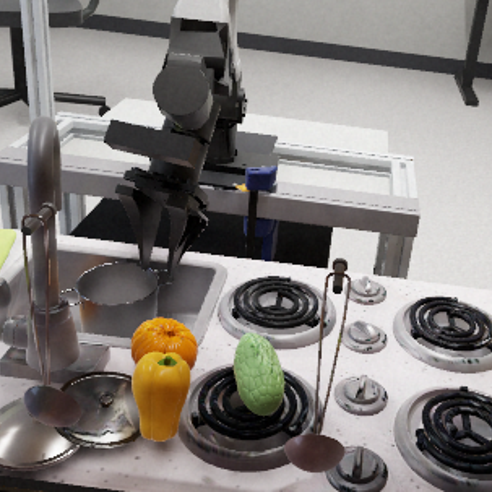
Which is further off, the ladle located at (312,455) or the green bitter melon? the green bitter melon
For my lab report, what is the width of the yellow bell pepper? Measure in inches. 1.6 inches
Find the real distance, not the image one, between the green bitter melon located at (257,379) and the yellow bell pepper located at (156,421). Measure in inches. 3.5 inches
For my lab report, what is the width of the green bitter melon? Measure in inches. 1.8 inches
